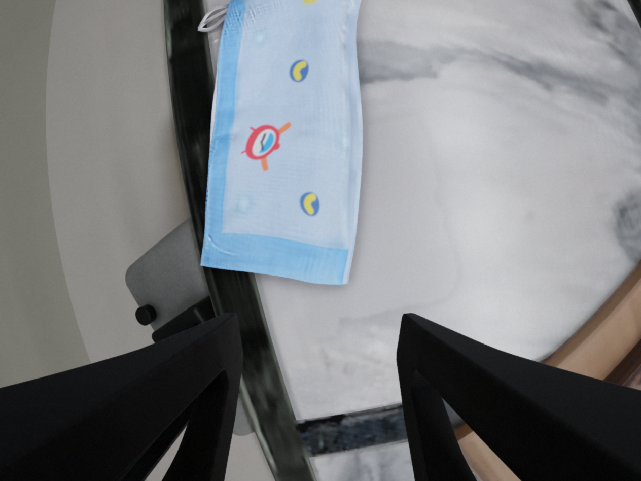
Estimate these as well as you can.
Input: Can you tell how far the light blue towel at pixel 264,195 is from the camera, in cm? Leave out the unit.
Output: 26.1
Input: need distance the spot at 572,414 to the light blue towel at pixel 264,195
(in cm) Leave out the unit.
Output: 25.4
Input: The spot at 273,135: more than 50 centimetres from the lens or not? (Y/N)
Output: N.
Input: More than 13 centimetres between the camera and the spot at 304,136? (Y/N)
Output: Y.
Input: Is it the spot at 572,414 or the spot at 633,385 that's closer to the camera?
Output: spot at 572,414
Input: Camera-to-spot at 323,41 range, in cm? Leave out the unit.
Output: 23.8
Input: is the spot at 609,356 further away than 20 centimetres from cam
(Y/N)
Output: Y.
